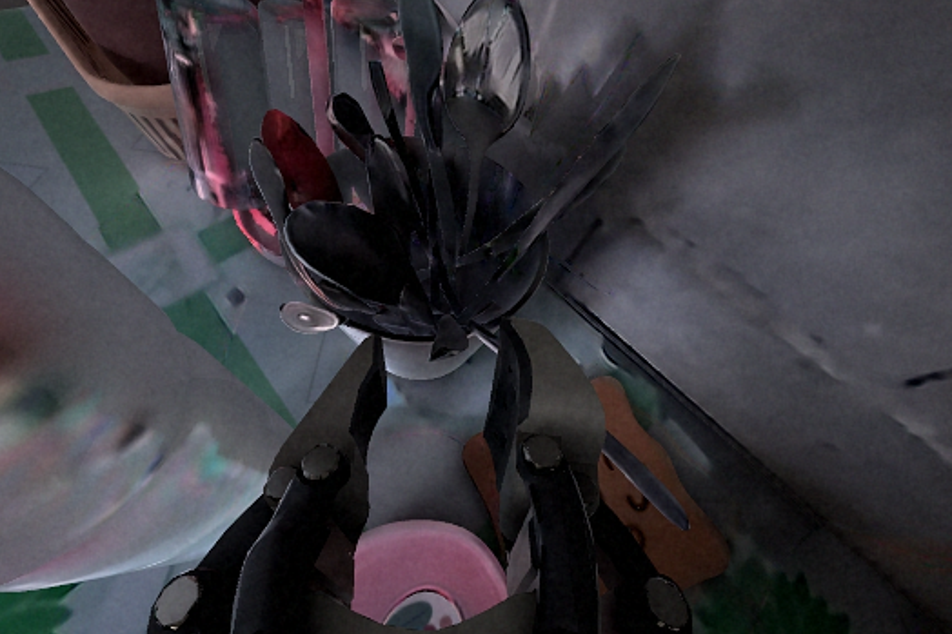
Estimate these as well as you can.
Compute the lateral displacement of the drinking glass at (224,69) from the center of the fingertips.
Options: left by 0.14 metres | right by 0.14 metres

left by 0.14 metres

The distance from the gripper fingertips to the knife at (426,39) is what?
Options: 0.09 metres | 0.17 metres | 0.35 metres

0.09 metres

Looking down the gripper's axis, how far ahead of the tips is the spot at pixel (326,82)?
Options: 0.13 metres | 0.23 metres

0.23 metres

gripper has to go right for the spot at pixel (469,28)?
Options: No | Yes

Yes

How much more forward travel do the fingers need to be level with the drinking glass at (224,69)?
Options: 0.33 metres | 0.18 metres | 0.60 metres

0.18 metres

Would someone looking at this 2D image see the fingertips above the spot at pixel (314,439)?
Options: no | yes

yes

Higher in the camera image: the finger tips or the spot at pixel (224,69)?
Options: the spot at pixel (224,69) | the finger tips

the spot at pixel (224,69)

